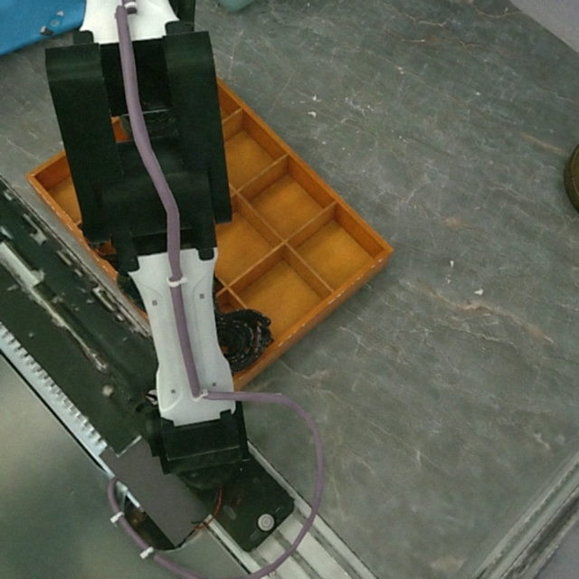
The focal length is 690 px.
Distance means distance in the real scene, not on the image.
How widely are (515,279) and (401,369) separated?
0.189 meters

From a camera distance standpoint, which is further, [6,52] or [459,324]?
[6,52]

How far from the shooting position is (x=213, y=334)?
1.727 ft

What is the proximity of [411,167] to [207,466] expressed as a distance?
0.470m

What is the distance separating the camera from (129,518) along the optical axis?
73.0 cm

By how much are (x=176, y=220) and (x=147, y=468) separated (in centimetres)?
40.9

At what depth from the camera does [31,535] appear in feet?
2.312

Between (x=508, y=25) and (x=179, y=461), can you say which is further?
(x=508, y=25)

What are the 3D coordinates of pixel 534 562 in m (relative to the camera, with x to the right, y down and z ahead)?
(0.275, 0.306, 0.773)

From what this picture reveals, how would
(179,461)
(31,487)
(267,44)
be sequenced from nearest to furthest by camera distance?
1. (179,461)
2. (31,487)
3. (267,44)

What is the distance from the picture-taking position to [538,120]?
0.936m

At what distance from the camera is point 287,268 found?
829 millimetres

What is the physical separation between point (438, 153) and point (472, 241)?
0.131 metres

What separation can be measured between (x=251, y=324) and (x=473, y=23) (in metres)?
0.567

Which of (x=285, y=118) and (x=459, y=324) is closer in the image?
(x=459, y=324)

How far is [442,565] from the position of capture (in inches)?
28.40

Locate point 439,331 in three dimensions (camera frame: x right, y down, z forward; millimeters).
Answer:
(177, 50, 817)

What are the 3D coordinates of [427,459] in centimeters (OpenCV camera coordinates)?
(15.2, 18.7, 76.1)

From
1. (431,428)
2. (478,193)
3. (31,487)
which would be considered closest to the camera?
(31,487)

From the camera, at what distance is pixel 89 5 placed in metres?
0.410

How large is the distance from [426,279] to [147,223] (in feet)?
1.583

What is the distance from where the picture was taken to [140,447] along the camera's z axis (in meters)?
0.744

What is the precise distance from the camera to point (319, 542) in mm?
729
